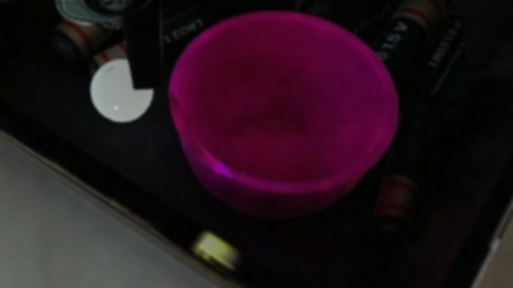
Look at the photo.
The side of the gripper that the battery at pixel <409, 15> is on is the right.
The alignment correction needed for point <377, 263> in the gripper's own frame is 2.4 centimeters right and 4.3 centimeters down.
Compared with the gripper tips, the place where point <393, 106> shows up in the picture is lower.
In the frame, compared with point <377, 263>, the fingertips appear higher.
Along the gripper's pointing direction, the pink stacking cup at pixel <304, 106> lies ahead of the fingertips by 4.6 centimeters.
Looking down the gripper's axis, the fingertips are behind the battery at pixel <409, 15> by 4.7 centimeters.
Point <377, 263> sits 6.4 centimeters from the gripper's fingertips.
